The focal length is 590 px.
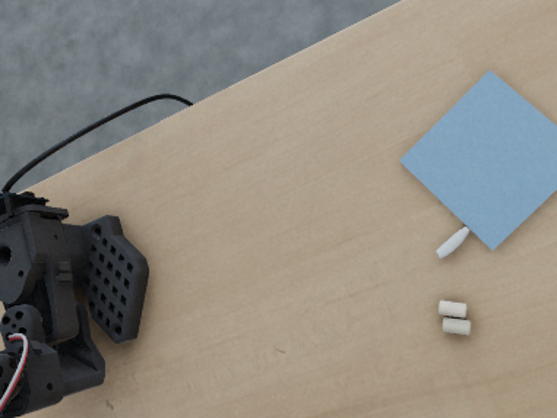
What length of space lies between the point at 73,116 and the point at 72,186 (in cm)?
101.4

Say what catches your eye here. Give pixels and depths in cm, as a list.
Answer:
- blue square sheet [509, 154]: 33.7 cm

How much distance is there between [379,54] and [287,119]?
0.073 m

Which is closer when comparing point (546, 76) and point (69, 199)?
point (546, 76)

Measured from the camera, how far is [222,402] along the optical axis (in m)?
0.388

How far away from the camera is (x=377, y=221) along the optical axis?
36.3cm

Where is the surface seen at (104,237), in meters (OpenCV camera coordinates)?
(-0.120, 0.019, 0.413)

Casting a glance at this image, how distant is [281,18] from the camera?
48.15 inches

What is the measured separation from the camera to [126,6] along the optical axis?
1362mm

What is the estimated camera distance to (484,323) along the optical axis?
337 millimetres

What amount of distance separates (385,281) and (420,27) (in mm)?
161

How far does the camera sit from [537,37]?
33.9 centimetres

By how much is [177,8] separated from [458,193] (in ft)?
3.662

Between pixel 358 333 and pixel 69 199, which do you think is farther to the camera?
pixel 69 199

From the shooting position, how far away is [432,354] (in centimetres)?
34.5

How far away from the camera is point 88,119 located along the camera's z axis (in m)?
1.370

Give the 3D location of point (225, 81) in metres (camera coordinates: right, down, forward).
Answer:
(-0.112, -0.275, 1.255)
